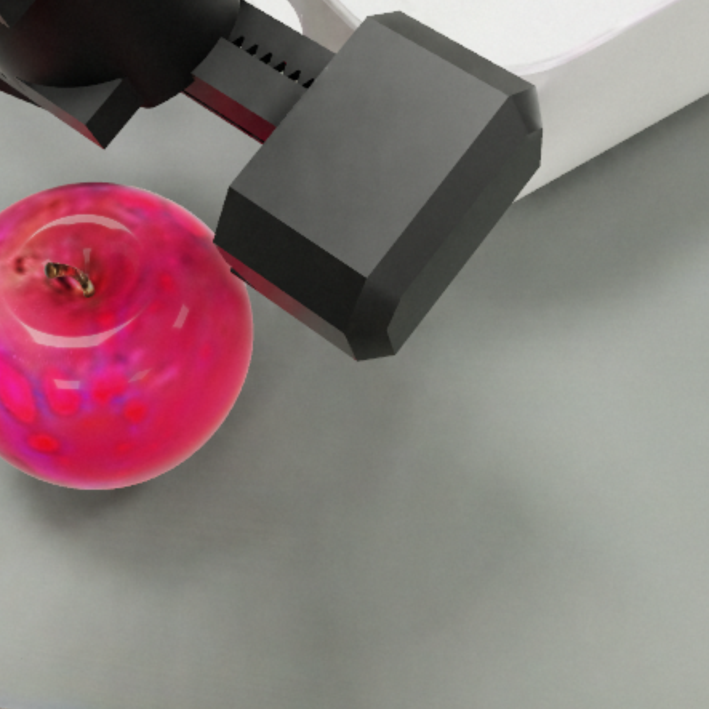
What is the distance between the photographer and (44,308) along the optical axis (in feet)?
0.783

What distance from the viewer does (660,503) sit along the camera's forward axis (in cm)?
29.8

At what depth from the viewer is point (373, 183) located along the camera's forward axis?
186 mm

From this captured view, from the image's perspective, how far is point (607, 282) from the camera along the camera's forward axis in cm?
33.7

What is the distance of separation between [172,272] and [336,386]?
83 millimetres

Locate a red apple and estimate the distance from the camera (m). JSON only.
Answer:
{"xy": [136, 360], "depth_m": 0.235}

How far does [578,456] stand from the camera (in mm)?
304

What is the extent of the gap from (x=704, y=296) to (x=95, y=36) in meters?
0.228

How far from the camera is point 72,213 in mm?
252

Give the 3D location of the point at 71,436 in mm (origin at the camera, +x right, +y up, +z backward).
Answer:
(-68, -20, -236)

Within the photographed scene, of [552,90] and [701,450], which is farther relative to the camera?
[701,450]

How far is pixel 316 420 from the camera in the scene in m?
0.305

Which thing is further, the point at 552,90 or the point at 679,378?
the point at 679,378

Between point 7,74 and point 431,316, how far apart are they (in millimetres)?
163

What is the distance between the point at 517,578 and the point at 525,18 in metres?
0.224

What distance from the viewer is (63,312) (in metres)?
0.239

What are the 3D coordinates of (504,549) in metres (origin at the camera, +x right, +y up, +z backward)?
(0.043, -0.056, -0.288)

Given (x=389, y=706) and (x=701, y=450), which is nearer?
(x=389, y=706)
